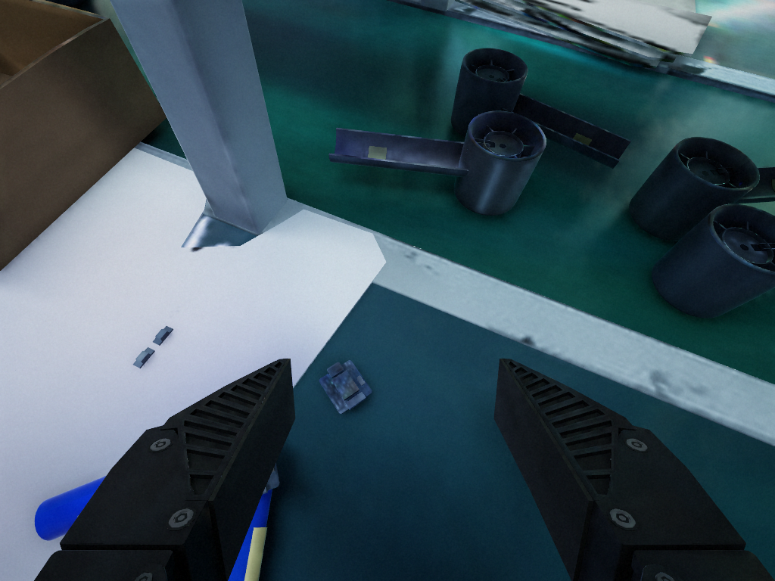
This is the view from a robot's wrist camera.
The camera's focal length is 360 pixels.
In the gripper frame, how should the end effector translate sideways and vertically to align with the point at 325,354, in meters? 0.044 meters left, 0.030 meters down
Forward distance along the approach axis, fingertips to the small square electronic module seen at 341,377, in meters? 0.063 meters
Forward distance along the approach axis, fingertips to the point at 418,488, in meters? 0.023 meters
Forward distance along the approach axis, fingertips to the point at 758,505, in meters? 0.025 meters
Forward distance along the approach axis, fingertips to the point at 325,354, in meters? 0.079 meters
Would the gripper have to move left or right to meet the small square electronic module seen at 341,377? left
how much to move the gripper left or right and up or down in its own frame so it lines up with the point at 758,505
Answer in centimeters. 20.9 centimeters right, 9.8 centimeters down
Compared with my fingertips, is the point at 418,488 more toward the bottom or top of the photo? bottom
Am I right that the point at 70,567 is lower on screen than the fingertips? yes
